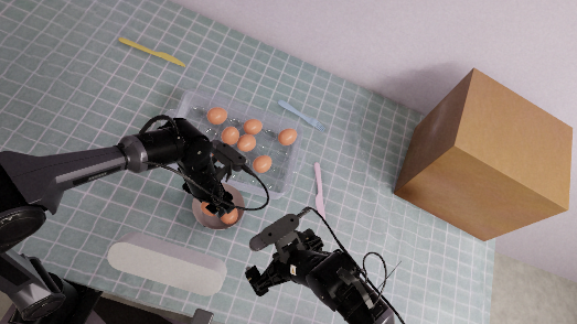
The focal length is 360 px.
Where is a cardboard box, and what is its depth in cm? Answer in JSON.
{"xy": [523, 157], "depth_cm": 88.2}
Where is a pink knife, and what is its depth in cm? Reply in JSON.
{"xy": [320, 202], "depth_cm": 98.4}
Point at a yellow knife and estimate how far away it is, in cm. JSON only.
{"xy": [170, 58], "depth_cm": 99.4}
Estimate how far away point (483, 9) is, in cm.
87.4
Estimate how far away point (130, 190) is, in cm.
84.0
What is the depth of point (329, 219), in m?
0.980
